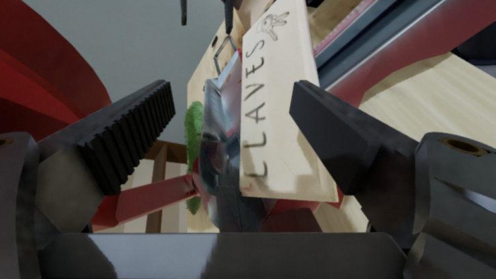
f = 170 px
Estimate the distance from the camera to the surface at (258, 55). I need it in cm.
approx. 27.1 cm
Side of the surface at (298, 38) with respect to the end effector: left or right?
right
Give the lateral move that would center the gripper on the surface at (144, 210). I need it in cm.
16.4 cm to the left
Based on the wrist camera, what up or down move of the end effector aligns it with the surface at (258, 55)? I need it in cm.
0.3 cm up
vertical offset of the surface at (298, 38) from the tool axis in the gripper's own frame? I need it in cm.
2.8 cm up
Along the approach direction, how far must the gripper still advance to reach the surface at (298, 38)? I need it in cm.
approx. 12.7 cm
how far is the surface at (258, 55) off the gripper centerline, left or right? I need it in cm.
3.9 cm to the right
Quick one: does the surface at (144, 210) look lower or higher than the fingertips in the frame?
lower
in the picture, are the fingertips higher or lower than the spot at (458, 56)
lower
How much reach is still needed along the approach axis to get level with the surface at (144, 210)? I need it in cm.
approx. 8.7 cm
